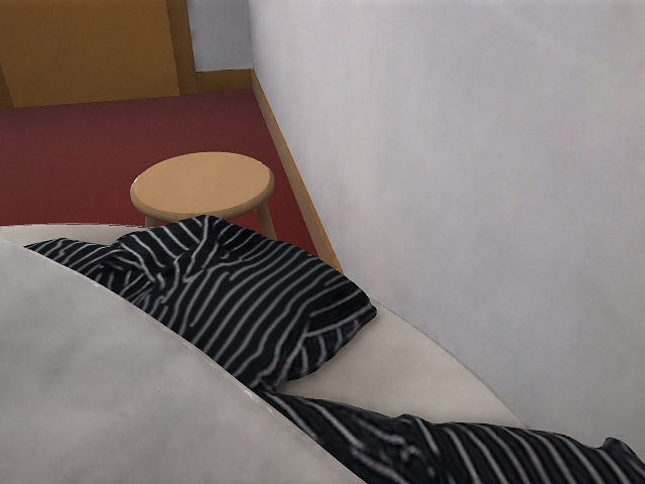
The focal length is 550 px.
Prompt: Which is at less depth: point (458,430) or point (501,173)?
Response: Point (458,430) sits closer.

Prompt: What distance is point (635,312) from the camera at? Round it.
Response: It's 45 centimeters away.

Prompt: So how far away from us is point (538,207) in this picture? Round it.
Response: That's 56 centimeters.

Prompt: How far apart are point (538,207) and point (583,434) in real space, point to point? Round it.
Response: Close to 23 centimeters.

